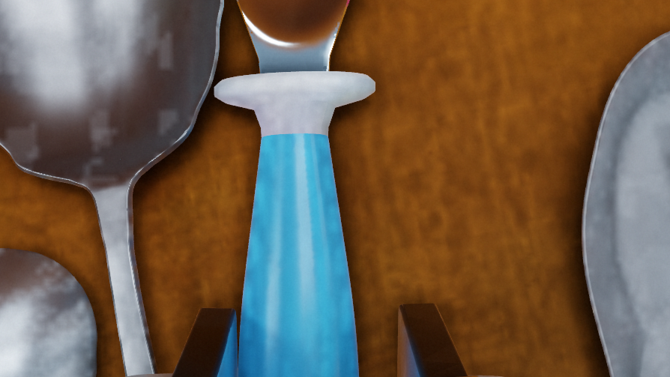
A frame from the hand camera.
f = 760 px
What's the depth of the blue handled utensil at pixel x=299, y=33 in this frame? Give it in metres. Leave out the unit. 0.158
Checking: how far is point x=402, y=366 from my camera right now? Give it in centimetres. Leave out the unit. 14.2
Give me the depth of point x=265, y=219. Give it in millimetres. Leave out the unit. 149
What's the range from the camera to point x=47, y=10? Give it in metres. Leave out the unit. 0.163
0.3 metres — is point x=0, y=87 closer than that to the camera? Yes.
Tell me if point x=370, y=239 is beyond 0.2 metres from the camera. No.
